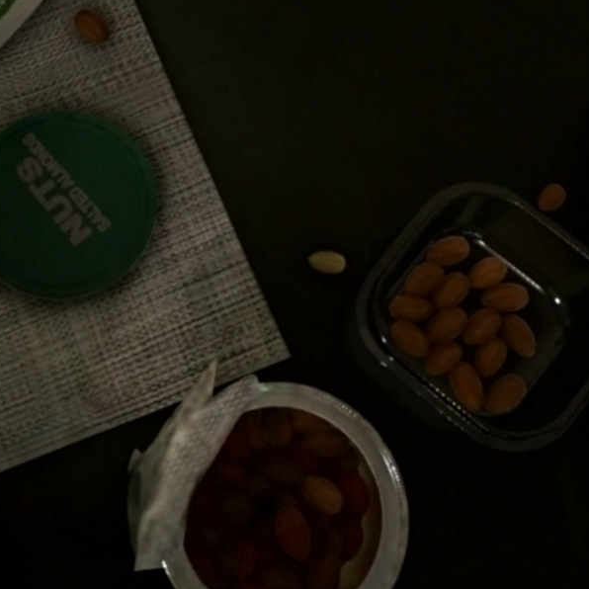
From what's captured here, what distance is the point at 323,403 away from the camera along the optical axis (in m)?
0.299

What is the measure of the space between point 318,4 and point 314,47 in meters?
0.023

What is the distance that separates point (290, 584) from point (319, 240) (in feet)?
0.463

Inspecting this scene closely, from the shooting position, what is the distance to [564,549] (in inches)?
14.38

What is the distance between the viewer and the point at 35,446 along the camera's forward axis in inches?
13.24

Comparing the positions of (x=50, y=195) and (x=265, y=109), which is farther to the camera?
(x=265, y=109)

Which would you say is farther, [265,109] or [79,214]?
[265,109]

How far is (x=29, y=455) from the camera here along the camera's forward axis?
0.335m

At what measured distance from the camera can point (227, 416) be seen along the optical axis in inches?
11.38

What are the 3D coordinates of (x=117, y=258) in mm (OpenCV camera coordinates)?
(-77, -15, 347)

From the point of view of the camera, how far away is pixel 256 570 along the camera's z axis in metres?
0.335

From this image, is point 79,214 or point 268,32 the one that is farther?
point 268,32

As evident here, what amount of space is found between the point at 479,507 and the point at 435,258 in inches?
4.06

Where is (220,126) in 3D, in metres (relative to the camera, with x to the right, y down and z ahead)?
(-0.034, -0.077, 0.372)

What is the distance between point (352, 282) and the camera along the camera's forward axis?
370 millimetres

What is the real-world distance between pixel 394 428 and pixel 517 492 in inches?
2.15

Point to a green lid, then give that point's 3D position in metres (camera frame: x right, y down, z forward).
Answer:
[79,232], at (-0.093, -0.027, 0.346)

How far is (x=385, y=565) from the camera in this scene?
0.964ft
